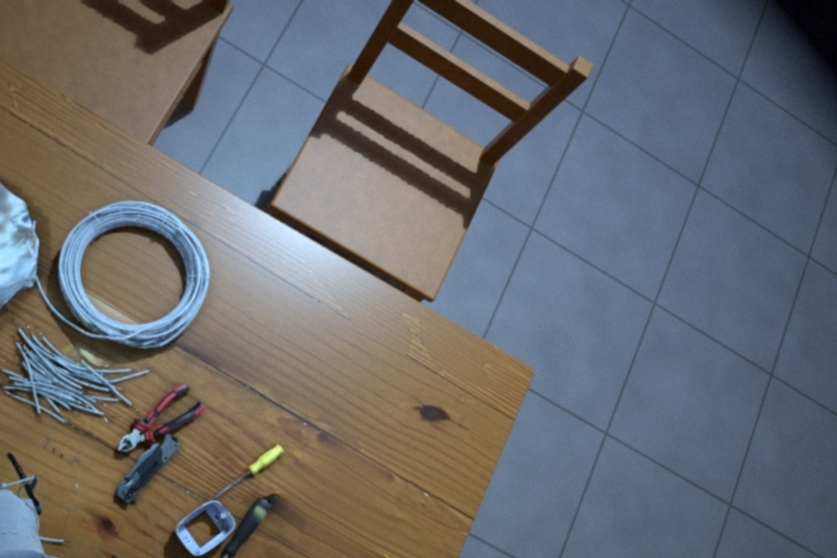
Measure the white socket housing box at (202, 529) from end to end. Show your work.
Actual span ≈ 8.8 cm
Opposite edges: (183, 544), (227, 511)
Span in the image = √((227 - 183)² + (544 - 511)²) = 55 px
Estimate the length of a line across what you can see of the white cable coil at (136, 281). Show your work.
Actual span ≈ 24.7 cm
Opposite edges: (71, 230), (190, 323)
Span in the image = √((190 - 71)² + (323 - 230)²) = 151 px
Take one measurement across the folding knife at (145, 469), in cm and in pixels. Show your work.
Actual span ≈ 13.1 cm
Opposite edges: (122, 500), (171, 436)
Span in the image = √((171 - 122)² + (500 - 436)²) = 81 px
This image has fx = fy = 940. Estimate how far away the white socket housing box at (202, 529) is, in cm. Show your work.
Distance from the camera = focal length × actual span / span in the image = 940 × 8.8 / 55 = 150.4 cm
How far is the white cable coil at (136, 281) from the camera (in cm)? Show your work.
Distance from the camera = focal length × actual span / span in the image = 940 × 24.7 / 151 = 153.8 cm
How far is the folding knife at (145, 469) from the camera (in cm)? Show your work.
Distance from the camera = focal length × actual span / span in the image = 940 × 13.1 / 81 = 152.0 cm
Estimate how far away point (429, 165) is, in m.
2.160
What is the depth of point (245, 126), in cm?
256.2
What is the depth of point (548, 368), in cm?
268.8
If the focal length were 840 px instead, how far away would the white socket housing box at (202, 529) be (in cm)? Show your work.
Distance from the camera = focal length × actual span / span in the image = 840 × 8.8 / 55 = 134.4 cm
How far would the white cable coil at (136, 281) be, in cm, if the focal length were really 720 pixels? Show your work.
Distance from the camera = focal length × actual span / span in the image = 720 × 24.7 / 151 = 117.8 cm
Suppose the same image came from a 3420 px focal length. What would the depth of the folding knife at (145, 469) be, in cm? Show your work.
Distance from the camera = focal length × actual span / span in the image = 3420 × 13.1 / 81 = 553.1 cm
